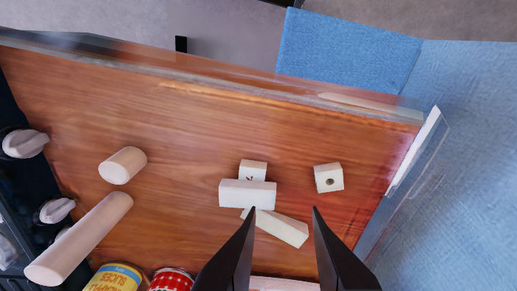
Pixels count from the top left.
To grasp the stove knob @ (46, 213), the jaws have to slide left.
To grasp the spot at (40, 114), the jaws have to slide left.
To grasp the long wooden block @ (293, 230), the jaws have to slide right.
To grasp the small cylinder @ (121, 163), the jaws have to slide left.
To grasp the long cylinder @ (117, 205), the jaws have to slide left.
To grasp the small block @ (330, 176), the jaws have to slide right.
